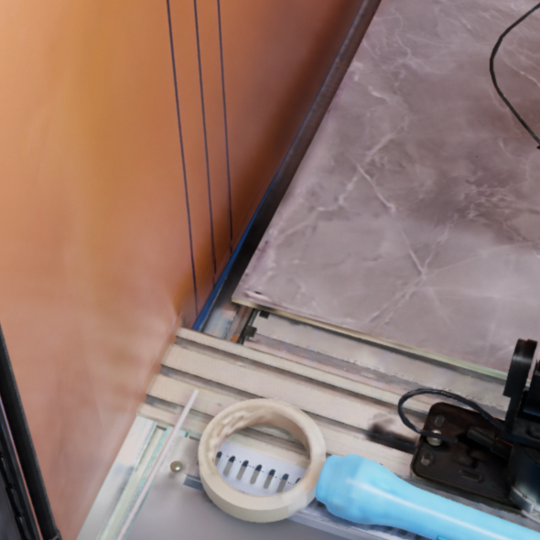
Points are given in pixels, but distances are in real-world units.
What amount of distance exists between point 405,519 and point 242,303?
0.860 ft

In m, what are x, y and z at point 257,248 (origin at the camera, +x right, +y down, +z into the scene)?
(-0.011, -0.019, 1.231)

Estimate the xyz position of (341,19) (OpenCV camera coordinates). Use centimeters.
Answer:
(7.1, -24.6, 139.5)

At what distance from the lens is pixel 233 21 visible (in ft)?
3.503

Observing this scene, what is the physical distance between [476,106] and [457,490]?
420 millimetres

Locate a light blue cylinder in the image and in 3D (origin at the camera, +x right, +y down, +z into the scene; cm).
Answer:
(342,482), at (5.3, 15.4, 102.9)

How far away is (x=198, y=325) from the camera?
4.044ft

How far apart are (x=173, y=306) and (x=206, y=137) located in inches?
5.66

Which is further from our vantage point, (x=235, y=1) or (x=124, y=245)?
(x=235, y=1)

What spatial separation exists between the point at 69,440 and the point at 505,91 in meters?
0.579

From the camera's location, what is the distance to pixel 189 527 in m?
1.059

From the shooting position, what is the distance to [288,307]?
46.92 inches

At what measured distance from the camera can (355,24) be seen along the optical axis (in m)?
1.456

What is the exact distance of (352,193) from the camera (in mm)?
1265

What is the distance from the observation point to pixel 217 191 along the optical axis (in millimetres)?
1163

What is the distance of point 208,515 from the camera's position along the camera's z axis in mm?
1065

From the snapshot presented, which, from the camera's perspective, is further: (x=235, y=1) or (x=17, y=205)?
(x=235, y=1)
